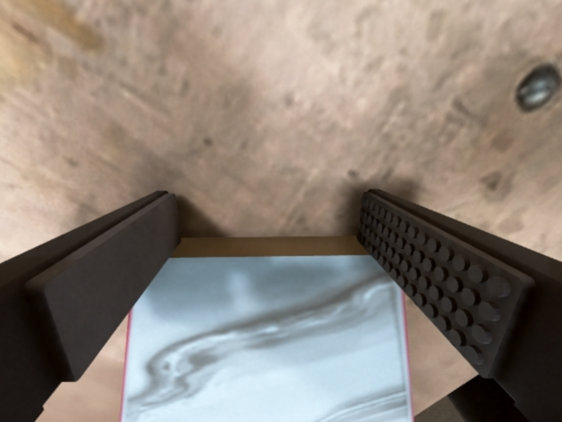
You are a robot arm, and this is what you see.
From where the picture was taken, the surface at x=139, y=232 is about 2.5 inches away.
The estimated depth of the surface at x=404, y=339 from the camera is 4.4 inches.
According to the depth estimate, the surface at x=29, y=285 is 1.3 inches from the camera.
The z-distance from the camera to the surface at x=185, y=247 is 3.8 inches.
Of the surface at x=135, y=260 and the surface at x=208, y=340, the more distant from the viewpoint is the surface at x=208, y=340.
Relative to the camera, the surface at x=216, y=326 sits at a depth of 4.0 inches.
